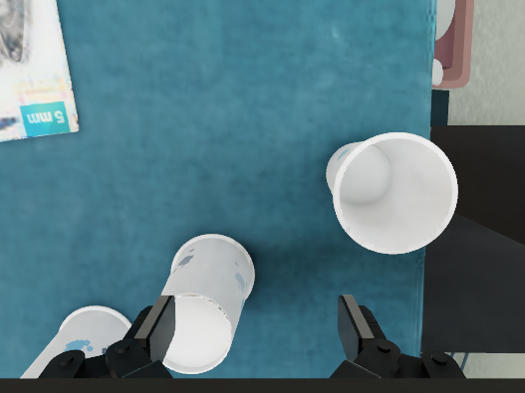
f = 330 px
For a straight-on approach to the white paper cup at (x=420, y=185), what lateral and vertical repositioning does the gripper need first in centimeters? Answer in JSON. Use signs: + is right and down.
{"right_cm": 11.3, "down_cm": -5.5}
How far must the arm move sideways so the gripper is aligned with the spot at (x=297, y=263) in centimeters? Answer in JSON. Use signs: + is right.
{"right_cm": 3.3}
what's the forward distance to the white paper cup at (x=420, y=185) from the fingertips along the gripper's pointing direction
(Unit: centimeters) Answer in JSON.
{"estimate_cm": 5.7}
The spot at (x=297, y=263): still ahead of the fingertips after they advance 8 cm in the direction they face? Answer in JSON.
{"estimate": true}
